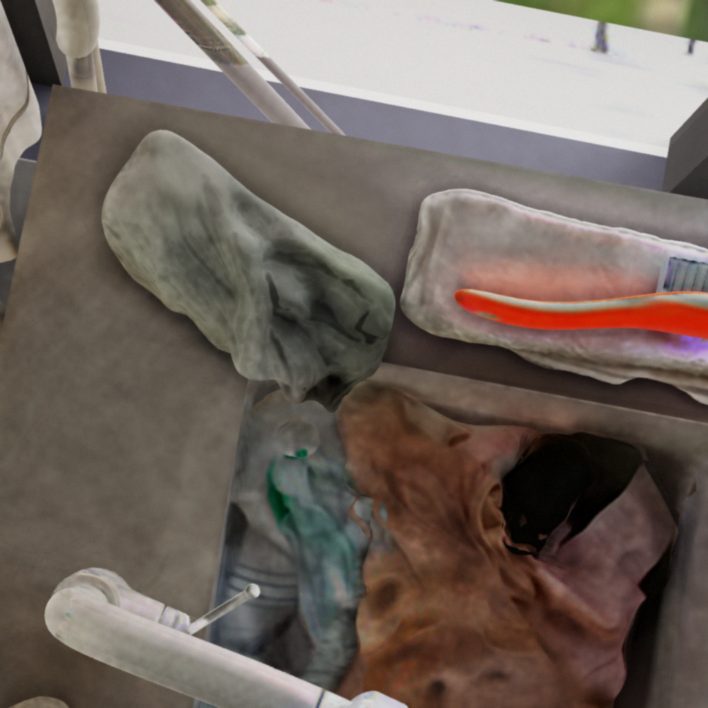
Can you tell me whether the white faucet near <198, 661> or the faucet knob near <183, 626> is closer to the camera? the white faucet
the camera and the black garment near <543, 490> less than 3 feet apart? no
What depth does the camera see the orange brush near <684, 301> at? 3.9 feet
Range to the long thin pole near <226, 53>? 4.8 feet
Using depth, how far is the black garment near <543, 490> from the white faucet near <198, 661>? 1.3 feet
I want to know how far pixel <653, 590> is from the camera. 4.4 feet
